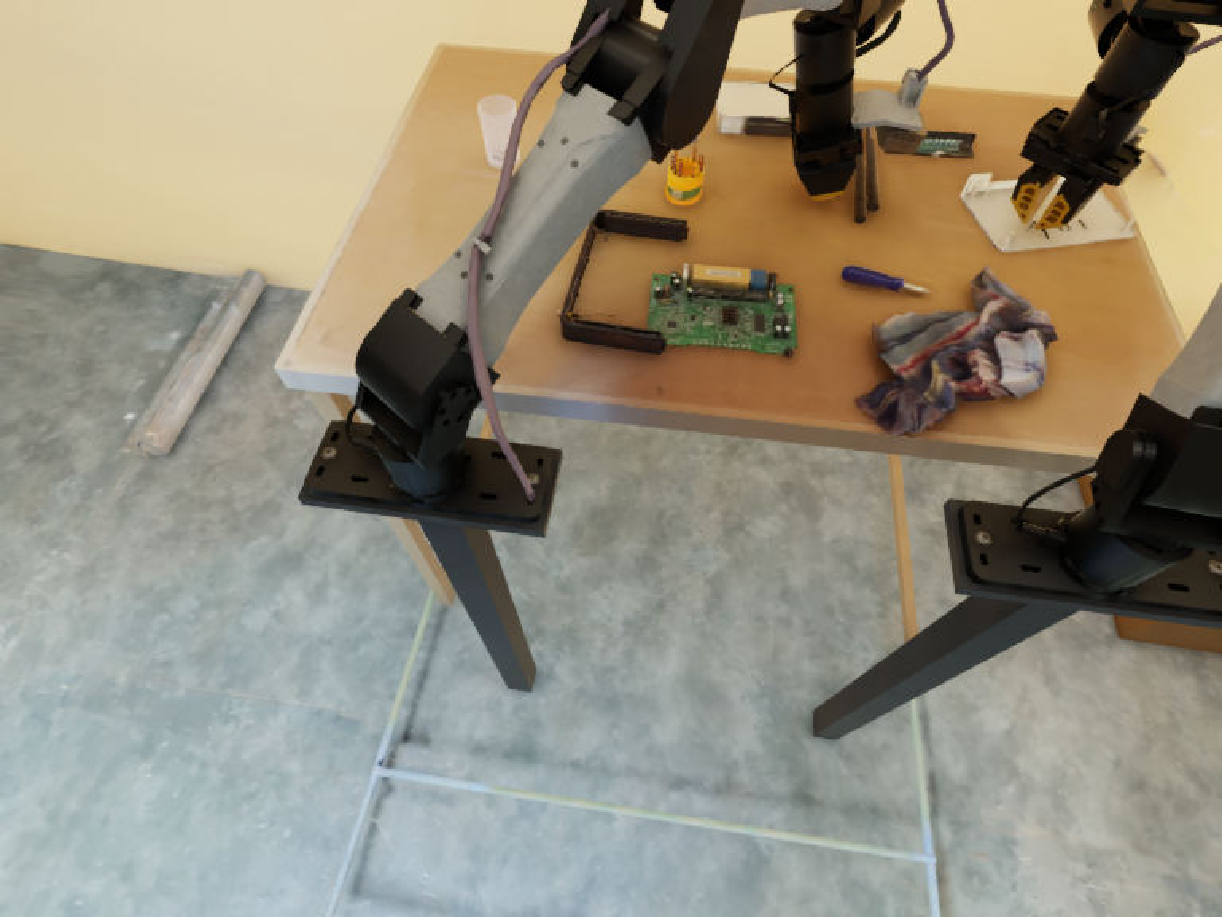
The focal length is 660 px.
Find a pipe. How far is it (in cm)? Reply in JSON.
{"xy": [163, 421], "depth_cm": 139.3}
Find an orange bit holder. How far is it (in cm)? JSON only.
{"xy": [680, 195], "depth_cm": 76.1}
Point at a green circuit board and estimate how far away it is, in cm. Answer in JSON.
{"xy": [704, 317], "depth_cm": 67.5}
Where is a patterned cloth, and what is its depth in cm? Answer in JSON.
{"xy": [957, 366], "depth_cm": 62.3}
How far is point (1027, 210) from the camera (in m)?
0.718
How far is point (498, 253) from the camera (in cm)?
44.6
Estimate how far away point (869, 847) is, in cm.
102.1
